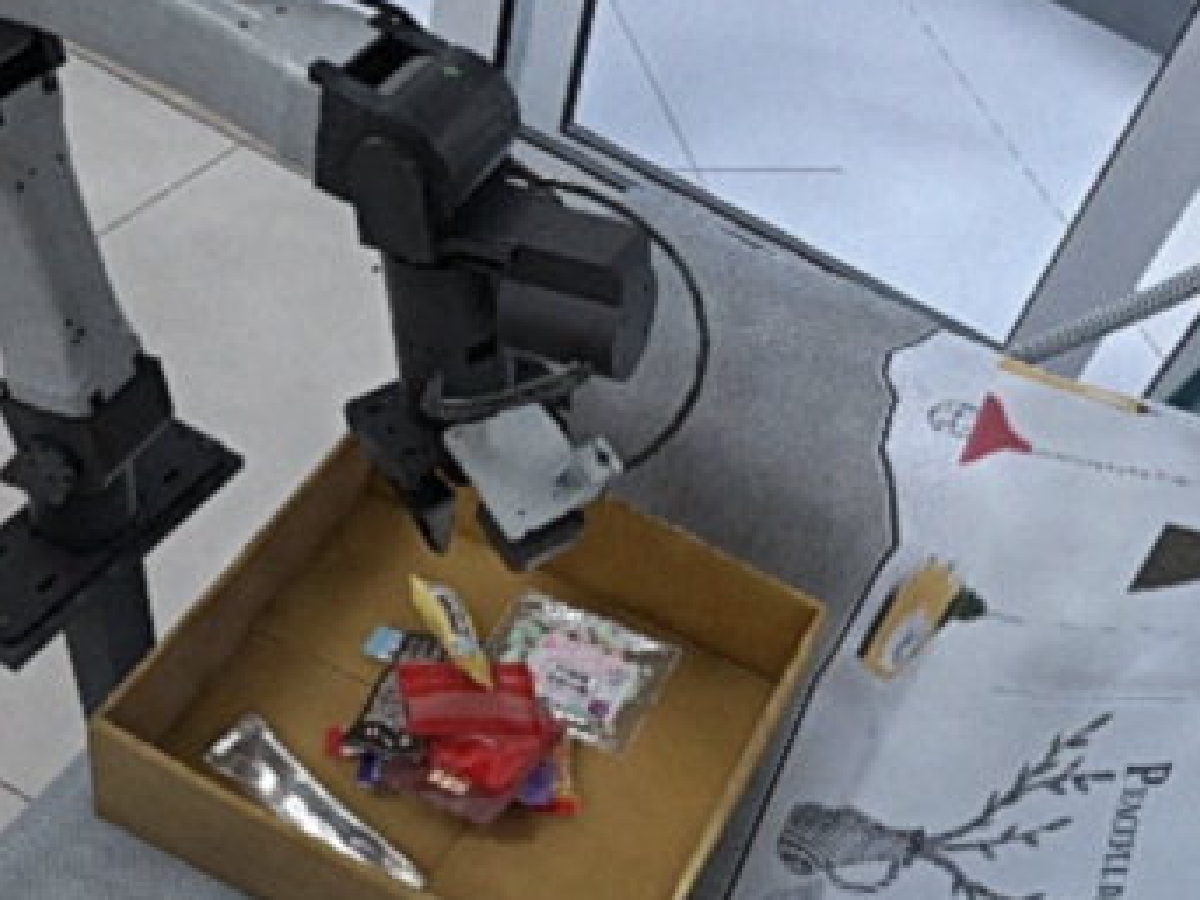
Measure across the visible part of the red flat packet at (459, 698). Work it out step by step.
True size ≈ 8.0 cm
Edges: (402, 698), (534, 698)
Apparent size = 534 - 402 = 132 px
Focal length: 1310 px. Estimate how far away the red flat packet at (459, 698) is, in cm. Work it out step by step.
Depth = focal length × true size / apparent size = 1310 × 8.0 / 132 = 79.4 cm
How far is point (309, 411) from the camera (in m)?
1.425
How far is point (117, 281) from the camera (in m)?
1.468
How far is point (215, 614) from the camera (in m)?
0.745
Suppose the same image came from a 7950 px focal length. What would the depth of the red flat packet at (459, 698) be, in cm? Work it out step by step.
Depth = focal length × true size / apparent size = 7950 × 8.0 / 132 = 481.8 cm
